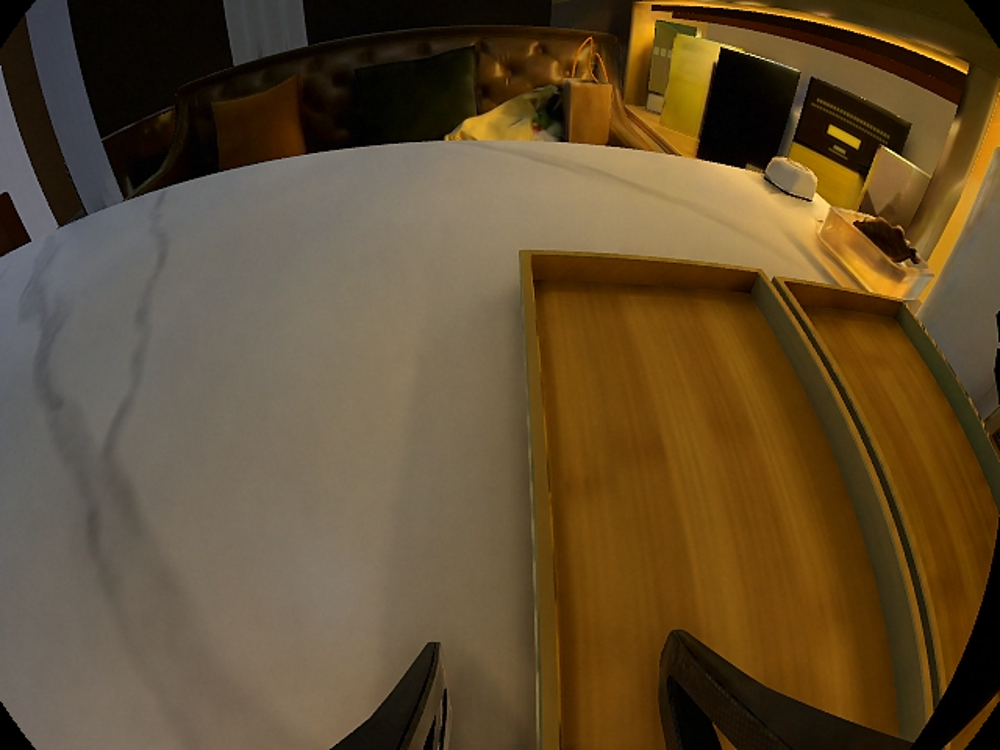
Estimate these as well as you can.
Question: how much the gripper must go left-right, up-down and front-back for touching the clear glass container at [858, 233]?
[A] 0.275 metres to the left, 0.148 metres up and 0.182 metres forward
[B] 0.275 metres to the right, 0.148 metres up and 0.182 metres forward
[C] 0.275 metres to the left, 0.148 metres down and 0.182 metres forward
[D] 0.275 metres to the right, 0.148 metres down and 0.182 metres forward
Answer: B

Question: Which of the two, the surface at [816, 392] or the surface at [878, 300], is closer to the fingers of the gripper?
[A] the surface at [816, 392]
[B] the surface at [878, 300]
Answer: A

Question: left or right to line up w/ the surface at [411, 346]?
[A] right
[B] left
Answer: B

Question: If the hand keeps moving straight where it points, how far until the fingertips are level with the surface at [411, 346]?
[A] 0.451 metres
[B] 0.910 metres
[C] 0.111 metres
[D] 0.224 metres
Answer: C

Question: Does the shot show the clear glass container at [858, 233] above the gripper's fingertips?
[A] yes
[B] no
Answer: A

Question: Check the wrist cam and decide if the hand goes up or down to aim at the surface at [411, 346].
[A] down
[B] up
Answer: B

